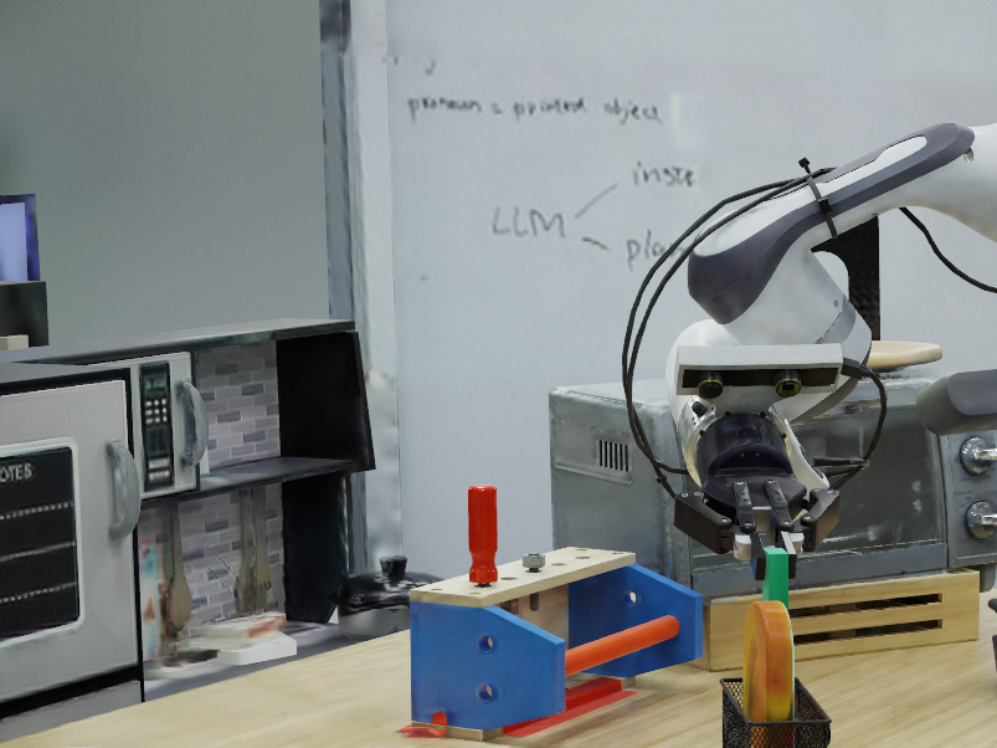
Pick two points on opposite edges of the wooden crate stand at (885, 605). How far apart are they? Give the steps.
Real size ≈ 6.9 cm
Edge pixels: (882, 580), (891, 650)
Apparent size = sqrt((891 - 882)^2 + (650 - 580)^2) = 71 px
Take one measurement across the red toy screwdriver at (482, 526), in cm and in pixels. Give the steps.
Real size ≈ 8.6 cm
Edge pixels: (482, 484), (482, 587)
Apparent size = 587 - 484 = 103 px
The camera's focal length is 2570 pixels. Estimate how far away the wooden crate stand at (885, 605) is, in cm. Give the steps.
Depth = focal length * real size / apparent size = 2570 * 6.9 / 71 = 249.8 cm
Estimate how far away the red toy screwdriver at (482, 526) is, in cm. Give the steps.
Depth = focal length * real size / apparent size = 2570 * 8.6 / 103 = 214.6 cm
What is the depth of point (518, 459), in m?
3.45
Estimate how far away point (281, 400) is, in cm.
314.3
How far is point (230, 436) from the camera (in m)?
3.06
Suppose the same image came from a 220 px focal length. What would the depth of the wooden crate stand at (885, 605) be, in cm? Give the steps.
Depth = focal length * real size / apparent size = 220 * 6.9 / 71 = 21.4 cm
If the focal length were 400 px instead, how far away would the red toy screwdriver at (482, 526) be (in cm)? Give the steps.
Depth = focal length * real size / apparent size = 400 * 8.6 / 103 = 33.4 cm
